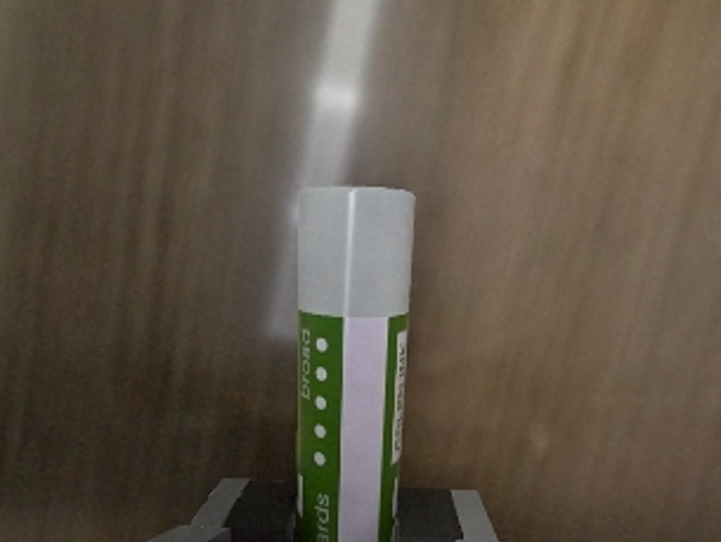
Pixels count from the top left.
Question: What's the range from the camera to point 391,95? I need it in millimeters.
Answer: It's about 96 mm away.

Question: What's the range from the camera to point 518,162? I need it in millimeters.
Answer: It's about 96 mm away.

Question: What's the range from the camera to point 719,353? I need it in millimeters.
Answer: It's about 96 mm away.

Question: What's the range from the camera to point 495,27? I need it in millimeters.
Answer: It's about 95 mm away.

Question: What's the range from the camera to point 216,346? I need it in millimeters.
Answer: It's about 100 mm away.

